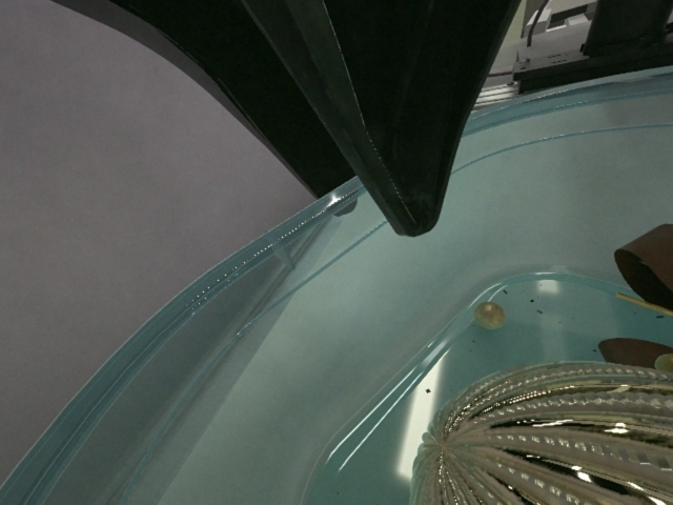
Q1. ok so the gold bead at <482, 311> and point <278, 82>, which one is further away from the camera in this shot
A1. Probably the gold bead at <482, 311>.

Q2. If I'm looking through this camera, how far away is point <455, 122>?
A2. It's about 2.8 in away.

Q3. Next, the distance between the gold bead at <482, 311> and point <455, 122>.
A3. approx 3.6 in

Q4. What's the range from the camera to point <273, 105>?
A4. Point <273, 105> sits about 3.3 in away.

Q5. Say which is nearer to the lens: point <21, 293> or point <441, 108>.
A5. point <441, 108>

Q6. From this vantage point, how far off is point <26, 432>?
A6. Close to 5.0 in.

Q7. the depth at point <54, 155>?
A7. Looks like 4.9 in.

